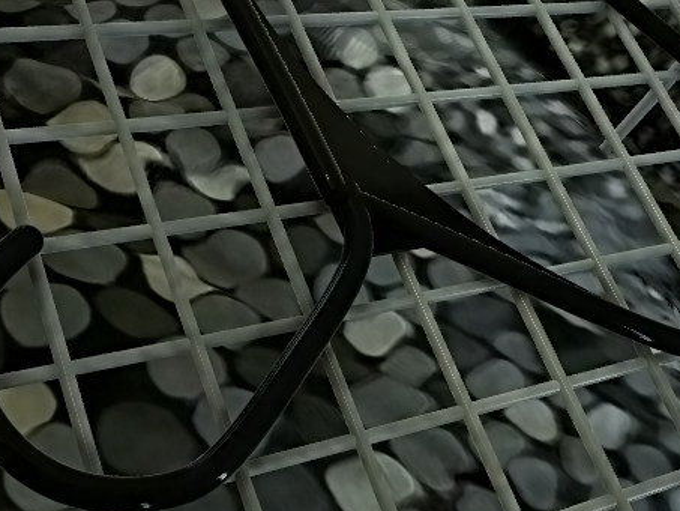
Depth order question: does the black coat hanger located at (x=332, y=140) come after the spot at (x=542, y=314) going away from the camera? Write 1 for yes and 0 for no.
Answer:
0
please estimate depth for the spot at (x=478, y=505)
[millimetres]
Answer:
About 348 mm.
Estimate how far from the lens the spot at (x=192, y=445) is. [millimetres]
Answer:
About 311 mm.
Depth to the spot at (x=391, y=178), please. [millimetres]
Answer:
About 218 mm.
